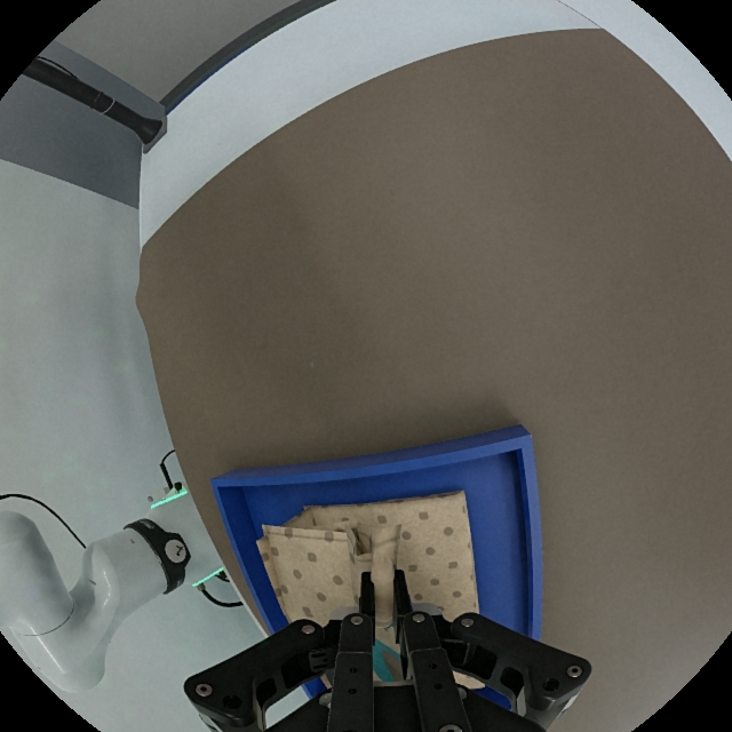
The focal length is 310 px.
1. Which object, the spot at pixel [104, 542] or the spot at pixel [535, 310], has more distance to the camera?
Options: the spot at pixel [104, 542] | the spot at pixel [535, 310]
the spot at pixel [104, 542]
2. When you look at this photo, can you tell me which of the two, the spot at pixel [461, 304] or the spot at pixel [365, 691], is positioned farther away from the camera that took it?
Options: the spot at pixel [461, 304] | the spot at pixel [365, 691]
the spot at pixel [461, 304]
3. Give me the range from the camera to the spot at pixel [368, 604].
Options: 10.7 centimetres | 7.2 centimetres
10.7 centimetres
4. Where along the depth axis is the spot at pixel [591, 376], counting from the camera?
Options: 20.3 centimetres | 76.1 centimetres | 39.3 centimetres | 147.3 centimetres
20.3 centimetres
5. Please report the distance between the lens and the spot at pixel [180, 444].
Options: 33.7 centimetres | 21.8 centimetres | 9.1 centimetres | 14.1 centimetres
33.7 centimetres
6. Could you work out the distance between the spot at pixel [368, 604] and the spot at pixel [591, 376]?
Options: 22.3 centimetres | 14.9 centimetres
22.3 centimetres
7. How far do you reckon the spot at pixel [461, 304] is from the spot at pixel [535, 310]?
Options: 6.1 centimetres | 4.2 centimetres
6.1 centimetres
